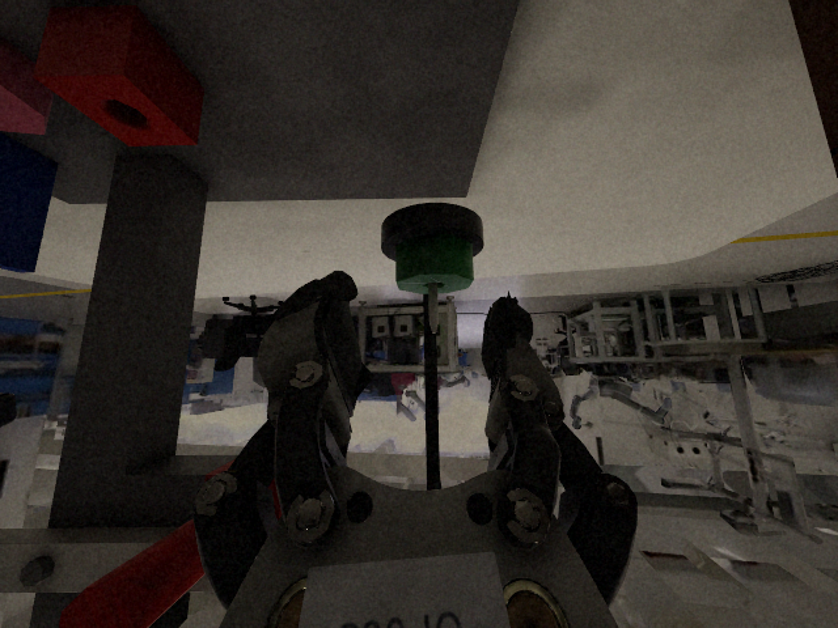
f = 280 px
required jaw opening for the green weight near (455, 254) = 23 millimetres
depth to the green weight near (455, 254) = 133 millimetres
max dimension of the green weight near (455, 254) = 39 millimetres
